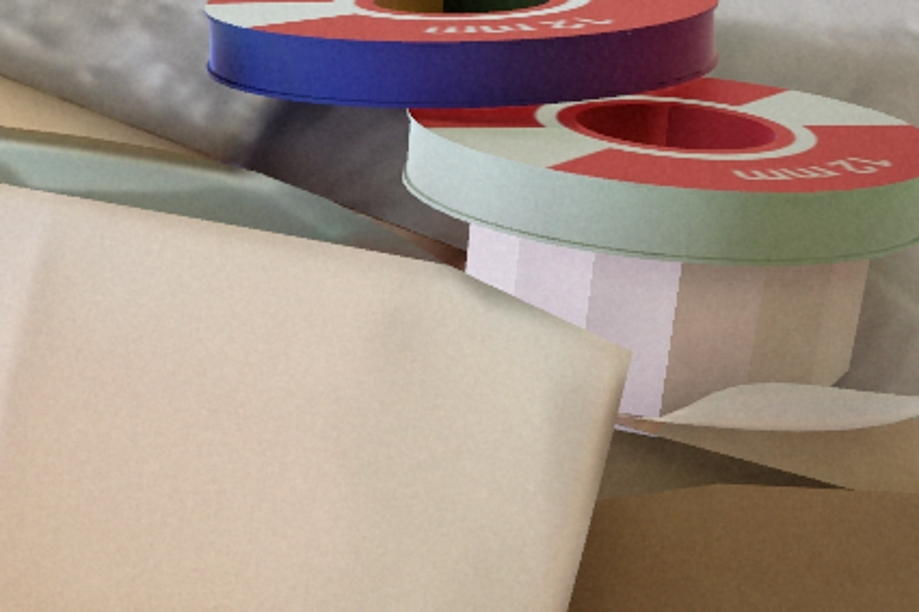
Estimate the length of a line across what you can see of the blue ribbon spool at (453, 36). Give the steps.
Real size ≈ 9.1 cm
Edge pixels: (210, 36), (713, 36)
Apparent size = 713 - 210 = 503 px
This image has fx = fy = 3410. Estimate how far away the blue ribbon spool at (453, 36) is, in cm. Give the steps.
Distance from the camera = focal length × real size / apparent size = 3410 × 9.1 / 503 = 61.7 cm
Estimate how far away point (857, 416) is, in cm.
54.0
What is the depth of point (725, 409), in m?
0.542
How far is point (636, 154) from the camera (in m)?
0.577
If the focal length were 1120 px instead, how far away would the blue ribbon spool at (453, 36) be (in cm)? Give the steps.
Distance from the camera = focal length × real size / apparent size = 1120 × 9.1 / 503 = 20.3 cm
